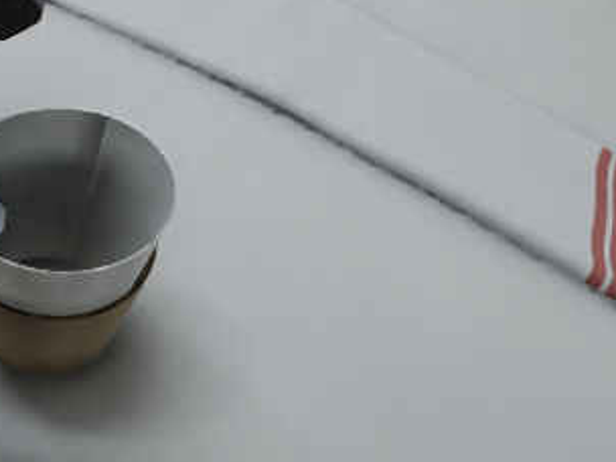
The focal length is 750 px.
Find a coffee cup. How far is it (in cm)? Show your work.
Position in the image: (69, 229)
Edges: (65, 107), (71, 370)
Apparent size = √((71 - 65)² + (370 - 107)²) = 263 px
Real size ≈ 10.2 cm
Distance from the camera = focal length · real size / apparent size = 750 · 10.2 / 263 = 29.1 cm
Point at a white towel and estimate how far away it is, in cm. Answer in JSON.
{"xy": [548, 201], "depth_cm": 42.2}
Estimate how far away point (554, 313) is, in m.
0.382
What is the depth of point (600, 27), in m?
0.596
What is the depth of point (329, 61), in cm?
44.5
